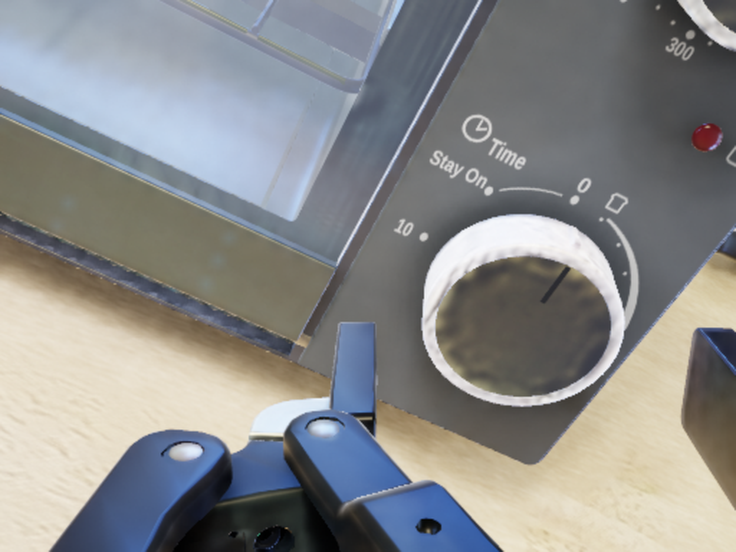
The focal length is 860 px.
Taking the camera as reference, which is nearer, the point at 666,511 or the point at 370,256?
the point at 370,256

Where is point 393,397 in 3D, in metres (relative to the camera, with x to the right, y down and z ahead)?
(0.006, 0.030, 0.216)

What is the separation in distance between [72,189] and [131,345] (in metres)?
0.050

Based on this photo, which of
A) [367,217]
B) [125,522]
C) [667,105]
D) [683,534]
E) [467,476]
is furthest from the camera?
[683,534]

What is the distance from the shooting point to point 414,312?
20.2 cm

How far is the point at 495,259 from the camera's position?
0.172m

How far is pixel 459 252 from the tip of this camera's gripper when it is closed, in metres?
0.026

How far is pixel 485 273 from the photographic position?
0.174 metres

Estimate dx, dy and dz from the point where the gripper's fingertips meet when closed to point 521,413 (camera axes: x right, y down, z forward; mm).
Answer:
(7, 17, 44)

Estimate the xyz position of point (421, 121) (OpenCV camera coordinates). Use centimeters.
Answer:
(1.1, -3.2, 17.8)

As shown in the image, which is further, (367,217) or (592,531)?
(592,531)

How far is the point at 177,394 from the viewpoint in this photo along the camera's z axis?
0.722 feet

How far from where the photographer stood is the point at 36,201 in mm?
195

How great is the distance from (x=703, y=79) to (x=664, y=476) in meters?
0.155

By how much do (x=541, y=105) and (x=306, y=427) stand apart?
8.8 centimetres

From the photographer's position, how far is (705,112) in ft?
0.559

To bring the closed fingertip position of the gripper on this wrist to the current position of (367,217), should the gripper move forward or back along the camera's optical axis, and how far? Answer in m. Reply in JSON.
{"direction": "forward", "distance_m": 0.021}

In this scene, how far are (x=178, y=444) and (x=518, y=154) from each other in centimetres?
9.7

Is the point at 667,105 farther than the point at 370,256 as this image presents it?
No

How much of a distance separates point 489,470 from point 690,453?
0.088 metres

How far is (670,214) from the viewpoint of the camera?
18.3 cm

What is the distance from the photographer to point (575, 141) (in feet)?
0.578

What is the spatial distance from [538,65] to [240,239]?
0.075 meters

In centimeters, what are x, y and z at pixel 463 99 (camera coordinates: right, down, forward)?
(1.9, -3.6, 17.4)

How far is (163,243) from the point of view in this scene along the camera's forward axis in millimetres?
198

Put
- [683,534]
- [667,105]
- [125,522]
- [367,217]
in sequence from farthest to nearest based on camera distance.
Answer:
1. [683,534]
2. [367,217]
3. [667,105]
4. [125,522]

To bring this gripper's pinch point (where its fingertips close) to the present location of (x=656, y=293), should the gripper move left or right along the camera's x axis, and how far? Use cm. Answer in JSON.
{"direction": "right", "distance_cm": 3.4}
